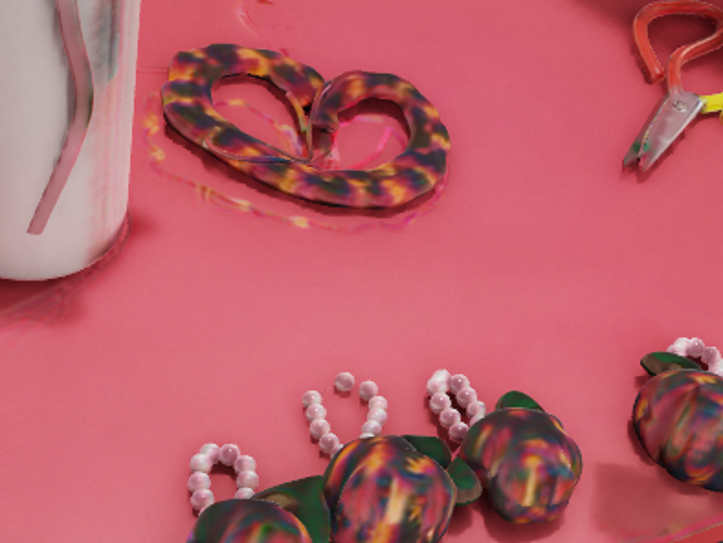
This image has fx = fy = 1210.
The camera is separated from the multicolour round ornament at pixel (402, 523) by 0.434 meters.
The actual distance between the multicolour round ornament at pixel (402, 523) and the scissors at pixel (652, 136) is close to 0.315 meters.
Of the scissors at pixel (652, 136) and the point at (202, 435), the camera is farther from the scissors at pixel (652, 136).
